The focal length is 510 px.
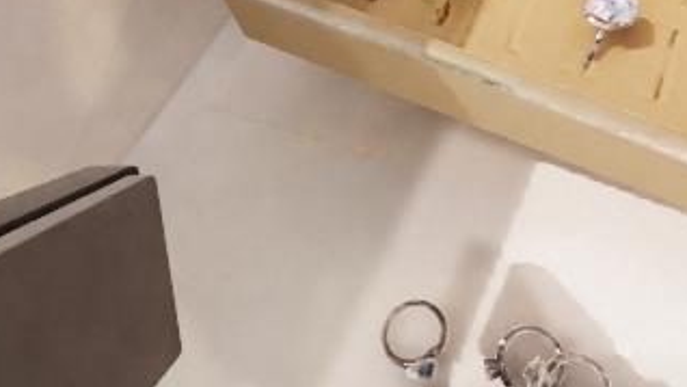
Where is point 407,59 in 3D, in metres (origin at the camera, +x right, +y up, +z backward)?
(0.017, 0.034, -0.125)

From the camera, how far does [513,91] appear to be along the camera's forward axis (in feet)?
0.375

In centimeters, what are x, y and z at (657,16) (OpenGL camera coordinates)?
(8.6, 4.8, -12.2)

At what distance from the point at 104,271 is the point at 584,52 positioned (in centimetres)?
11.6

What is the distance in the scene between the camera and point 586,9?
11.4 cm

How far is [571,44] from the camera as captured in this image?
123 mm

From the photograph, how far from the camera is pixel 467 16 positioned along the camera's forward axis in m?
0.131

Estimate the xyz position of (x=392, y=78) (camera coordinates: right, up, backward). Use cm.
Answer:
(1.5, 3.2, -13.9)

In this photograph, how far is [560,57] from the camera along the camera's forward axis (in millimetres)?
122

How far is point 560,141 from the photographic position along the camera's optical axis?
0.125 metres

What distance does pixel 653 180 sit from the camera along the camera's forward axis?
0.120 m

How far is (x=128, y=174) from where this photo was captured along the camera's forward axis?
0.230 ft

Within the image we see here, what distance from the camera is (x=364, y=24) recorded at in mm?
123
